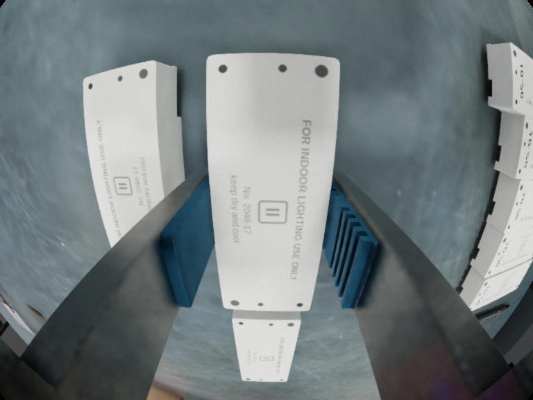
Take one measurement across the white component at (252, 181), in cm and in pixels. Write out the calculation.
Physical size ~ 3.7 cm
Edges: (209, 181), (331, 181)
Size in pixels = 331 - 209 = 122 px
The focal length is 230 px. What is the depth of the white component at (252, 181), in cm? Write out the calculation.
Depth = focal length * physical size / size in pixels = 230 * 3.7 / 122 = 7.0 cm
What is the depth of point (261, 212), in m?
0.071
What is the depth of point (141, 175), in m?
0.078
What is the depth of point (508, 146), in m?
0.076
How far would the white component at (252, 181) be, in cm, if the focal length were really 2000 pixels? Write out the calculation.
Depth = focal length * physical size / size in pixels = 2000 * 3.7 / 122 = 60.7 cm
